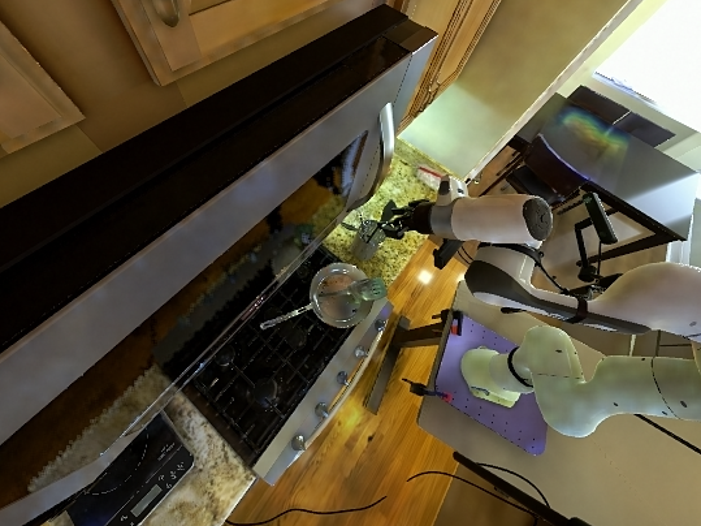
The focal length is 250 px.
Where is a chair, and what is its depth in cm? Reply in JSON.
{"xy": [545, 172], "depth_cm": 188.9}
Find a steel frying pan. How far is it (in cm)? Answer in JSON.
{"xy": [341, 310], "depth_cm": 105.1}
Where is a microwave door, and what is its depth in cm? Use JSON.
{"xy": [46, 406], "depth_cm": 19.4}
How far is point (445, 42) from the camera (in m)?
0.64
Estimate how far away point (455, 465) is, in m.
1.63
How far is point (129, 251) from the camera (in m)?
0.17
